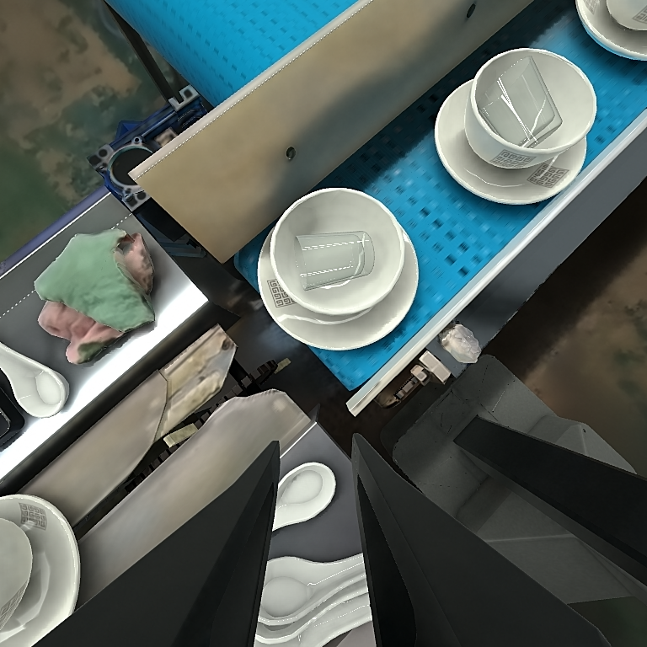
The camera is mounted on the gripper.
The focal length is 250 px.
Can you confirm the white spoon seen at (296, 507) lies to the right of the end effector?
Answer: nope
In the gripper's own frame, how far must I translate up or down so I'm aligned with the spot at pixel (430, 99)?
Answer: 253 mm up
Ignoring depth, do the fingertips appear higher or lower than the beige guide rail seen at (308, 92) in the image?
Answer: lower
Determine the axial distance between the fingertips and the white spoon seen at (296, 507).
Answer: approx. 84 mm
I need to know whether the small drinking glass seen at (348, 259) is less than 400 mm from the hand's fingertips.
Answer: yep
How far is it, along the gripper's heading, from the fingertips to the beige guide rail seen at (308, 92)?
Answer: approx. 144 mm
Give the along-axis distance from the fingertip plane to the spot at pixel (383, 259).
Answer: approx. 153 mm
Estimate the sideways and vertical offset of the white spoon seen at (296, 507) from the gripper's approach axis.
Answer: 20 mm left, then 144 mm down
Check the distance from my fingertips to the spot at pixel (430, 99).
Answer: approx. 394 mm
